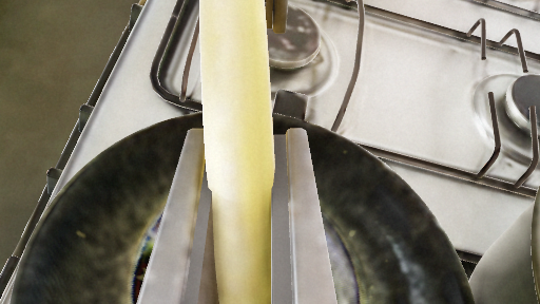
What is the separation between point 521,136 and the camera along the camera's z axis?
1.494ft

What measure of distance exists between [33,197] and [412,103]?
1.004 meters

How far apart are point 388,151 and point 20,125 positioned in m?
1.137

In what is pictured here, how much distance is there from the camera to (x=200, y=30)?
0.303 ft

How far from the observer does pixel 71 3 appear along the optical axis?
5.073 feet

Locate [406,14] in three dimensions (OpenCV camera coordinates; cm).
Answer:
(14.6, -14.7, 53.3)

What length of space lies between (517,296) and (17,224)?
1.137 meters

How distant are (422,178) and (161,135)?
22.6 cm

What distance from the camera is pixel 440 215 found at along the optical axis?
1.296 ft

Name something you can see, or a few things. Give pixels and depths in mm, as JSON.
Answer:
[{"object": "stove grate", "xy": [421, 23], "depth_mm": 513}]

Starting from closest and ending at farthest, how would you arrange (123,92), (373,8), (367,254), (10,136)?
(367,254) → (123,92) → (373,8) → (10,136)

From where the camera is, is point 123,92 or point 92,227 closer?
point 92,227

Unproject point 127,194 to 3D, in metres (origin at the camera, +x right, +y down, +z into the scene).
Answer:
(-0.083, 0.025, 0.289)

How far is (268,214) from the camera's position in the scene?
0.090 m

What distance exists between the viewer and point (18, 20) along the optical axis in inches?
57.76

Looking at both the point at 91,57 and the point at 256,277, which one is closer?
the point at 256,277

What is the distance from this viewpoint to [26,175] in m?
1.201

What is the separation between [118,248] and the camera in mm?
285
